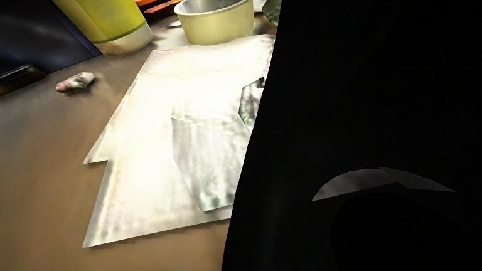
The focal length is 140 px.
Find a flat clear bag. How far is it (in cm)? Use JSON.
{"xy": [218, 164], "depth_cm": 6.8}
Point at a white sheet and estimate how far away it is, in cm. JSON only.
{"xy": [198, 84], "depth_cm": 11.0}
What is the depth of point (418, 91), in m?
0.046
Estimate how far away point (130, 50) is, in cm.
16.8
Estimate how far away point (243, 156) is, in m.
0.069
